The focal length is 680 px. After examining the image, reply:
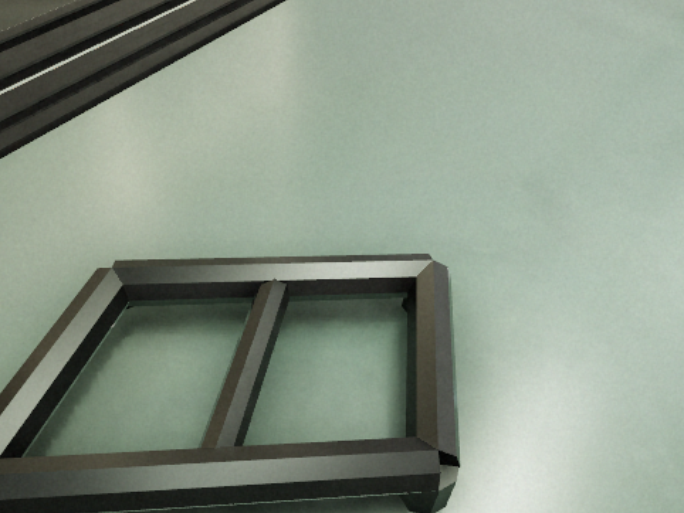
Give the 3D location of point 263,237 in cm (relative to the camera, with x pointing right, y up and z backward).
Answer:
(-3.2, 0.8, -27.9)

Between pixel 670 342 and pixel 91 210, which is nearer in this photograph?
pixel 670 342

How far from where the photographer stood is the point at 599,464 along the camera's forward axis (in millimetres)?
219

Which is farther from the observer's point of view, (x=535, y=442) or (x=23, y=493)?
(x=535, y=442)

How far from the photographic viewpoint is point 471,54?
1.328 feet

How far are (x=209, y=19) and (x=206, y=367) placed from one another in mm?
259

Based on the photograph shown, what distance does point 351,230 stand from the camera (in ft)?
0.940

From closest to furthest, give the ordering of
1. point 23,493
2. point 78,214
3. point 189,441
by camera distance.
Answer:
point 23,493 < point 189,441 < point 78,214

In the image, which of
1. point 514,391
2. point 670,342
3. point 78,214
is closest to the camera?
point 514,391

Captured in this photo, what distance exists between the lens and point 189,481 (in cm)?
17.9

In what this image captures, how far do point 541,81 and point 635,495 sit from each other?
0.252 meters

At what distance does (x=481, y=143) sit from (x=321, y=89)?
0.091m

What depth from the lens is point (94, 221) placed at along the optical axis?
27.7cm

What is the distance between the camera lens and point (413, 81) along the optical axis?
377 mm

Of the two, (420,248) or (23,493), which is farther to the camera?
(420,248)

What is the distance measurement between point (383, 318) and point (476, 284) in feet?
0.142

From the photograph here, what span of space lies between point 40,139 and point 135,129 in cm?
4.2

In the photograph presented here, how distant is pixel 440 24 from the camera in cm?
42.9

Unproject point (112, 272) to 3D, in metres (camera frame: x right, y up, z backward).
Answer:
(-0.076, -0.005, -0.225)

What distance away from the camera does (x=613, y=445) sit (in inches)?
8.82

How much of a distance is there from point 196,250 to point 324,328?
0.063 metres

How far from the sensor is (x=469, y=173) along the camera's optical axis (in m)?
0.321

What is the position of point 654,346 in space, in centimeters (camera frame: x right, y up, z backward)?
(11.9, -3.4, -25.6)
